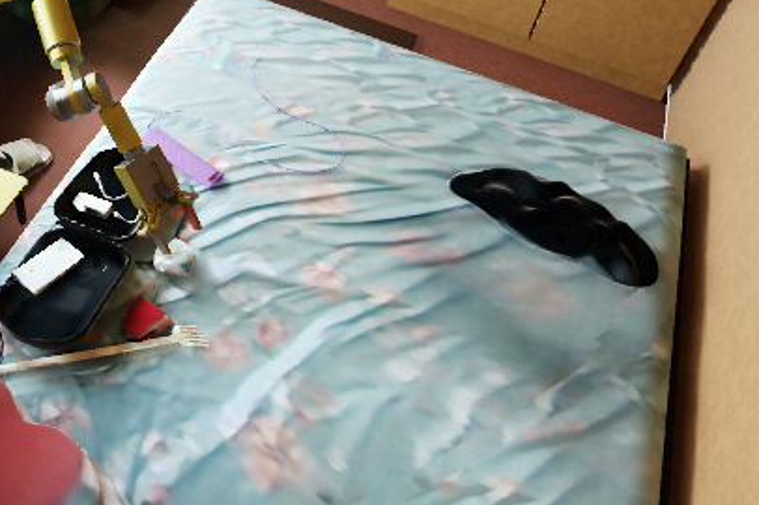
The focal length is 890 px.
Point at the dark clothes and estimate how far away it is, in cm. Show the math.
Pixel: (582, 225)
Opposite edges: (460, 173), (657, 263)
Span in pixels = √((657 - 460)² + (263 - 173)²) = 217 px
True span ≈ 50.4 cm
Distance = focal length · true span / span in pixels = 890 · 50.4 / 217 = 206.7 cm
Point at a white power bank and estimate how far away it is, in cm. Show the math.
Pixel: (38, 266)
Opposite edges: (24, 284), (74, 246)
Span in pixels = √((74 - 24)² + (284 - 246)²) = 63 px
True span ≈ 12.9 cm
Distance = focal length · true span / span in pixels = 890 · 12.9 / 63 = 182.2 cm
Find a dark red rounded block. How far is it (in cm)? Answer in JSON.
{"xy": [144, 317], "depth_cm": 172.1}
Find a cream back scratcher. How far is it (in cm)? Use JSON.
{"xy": [161, 341], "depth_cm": 171.1}
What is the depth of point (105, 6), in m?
2.849
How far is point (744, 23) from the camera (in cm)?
258.0
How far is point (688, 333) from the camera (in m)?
2.137
